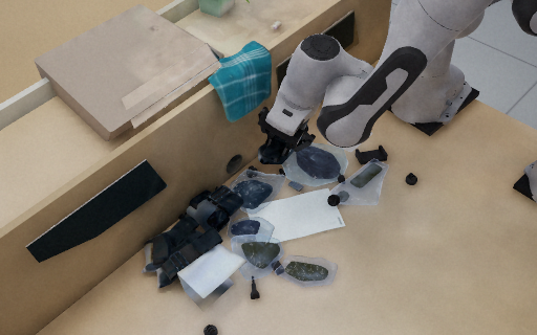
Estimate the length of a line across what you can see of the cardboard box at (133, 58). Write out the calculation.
Actual size ≈ 28.9 cm
Endpoints: (68, 105), (179, 27)
Apparent size = √((179 − 68)² + (105 − 27)²) = 136 px
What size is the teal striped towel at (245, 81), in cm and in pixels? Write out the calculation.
Actual size ≈ 12.2 cm
Endpoints: (231, 55), (259, 105)
Apparent size = √((259 − 231)² + (105 − 55)²) = 57 px
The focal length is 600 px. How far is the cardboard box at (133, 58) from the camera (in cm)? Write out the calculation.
Distance = focal length × actual size / apparent size = 600 × 28.9 / 136 = 127.5 cm
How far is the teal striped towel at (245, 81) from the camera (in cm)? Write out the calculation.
Distance = focal length × actual size / apparent size = 600 × 12.2 / 57 = 128.4 cm
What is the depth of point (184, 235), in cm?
128.1
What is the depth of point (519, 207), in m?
1.33
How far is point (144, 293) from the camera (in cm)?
124.2
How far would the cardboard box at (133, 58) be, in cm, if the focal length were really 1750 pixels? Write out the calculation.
Distance = focal length × actual size / apparent size = 1750 × 28.9 / 136 = 371.9 cm
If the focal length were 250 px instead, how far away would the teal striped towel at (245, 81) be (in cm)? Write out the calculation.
Distance = focal length × actual size / apparent size = 250 × 12.2 / 57 = 53.5 cm
